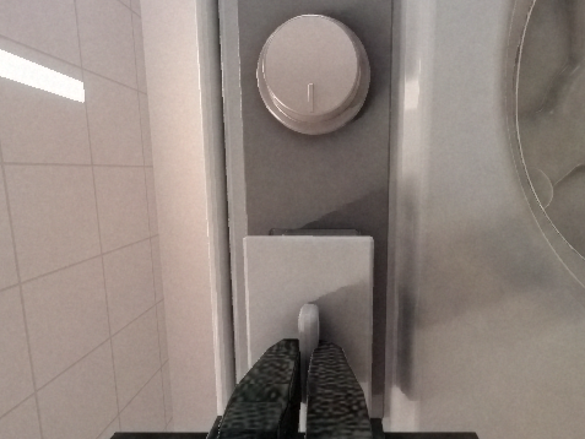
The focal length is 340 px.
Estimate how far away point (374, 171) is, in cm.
15.8
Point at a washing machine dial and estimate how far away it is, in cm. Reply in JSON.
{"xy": [297, 82], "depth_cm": 13.5}
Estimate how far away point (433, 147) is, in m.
0.142
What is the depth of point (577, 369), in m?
0.156
